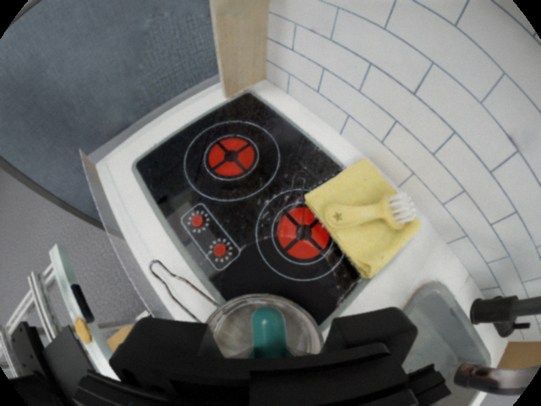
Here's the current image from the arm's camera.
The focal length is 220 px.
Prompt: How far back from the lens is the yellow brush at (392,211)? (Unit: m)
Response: 0.188 m.

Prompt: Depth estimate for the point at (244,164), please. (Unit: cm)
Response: 23.1 cm.

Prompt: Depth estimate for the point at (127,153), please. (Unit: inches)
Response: 9.4 in.

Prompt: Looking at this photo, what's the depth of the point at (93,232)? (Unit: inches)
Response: 32.1 in.

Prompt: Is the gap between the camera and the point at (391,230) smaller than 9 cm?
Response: No.

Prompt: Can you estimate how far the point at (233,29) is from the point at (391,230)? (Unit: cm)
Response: 28.2 cm.

